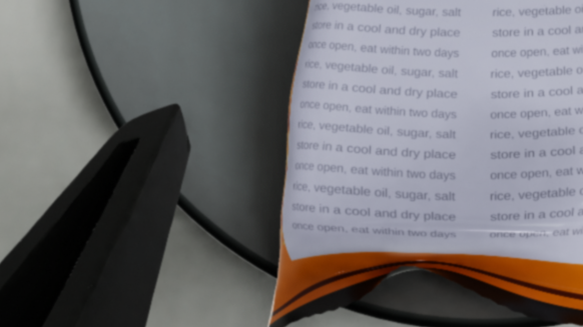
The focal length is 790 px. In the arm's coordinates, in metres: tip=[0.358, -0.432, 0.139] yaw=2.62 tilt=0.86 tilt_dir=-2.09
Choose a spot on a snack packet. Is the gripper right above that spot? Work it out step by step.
Snack packet: pixel (430, 103)
Spot straight below the gripper: (471, 172)
Gap right in the picture ≈ -0.008 m
Gap up in the picture ≈ 0.015 m
Picture right, in the arm's axes = (cos(yaw), sin(yaw)) = (cos(2.62), sin(2.62)) = (-0.867, 0.498)
Picture up, in the arm's axes = (-sin(yaw), cos(yaw)) = (-0.498, -0.867)
Move = gap right × picture right + gap up × picture up = -0.008 × (-0.867, 0.498) + 0.015 × (-0.498, -0.867) = (-0.001, -0.017) m
Goal = tip + move = (0.358, -0.432) + (-0.001, -0.017) = (0.357, -0.449) m
Distance to move = √((-0.001)² + (-0.017)²) = 0.017 m
Lined up (within 0.02 m)? 0.017 < 0.02, so yes
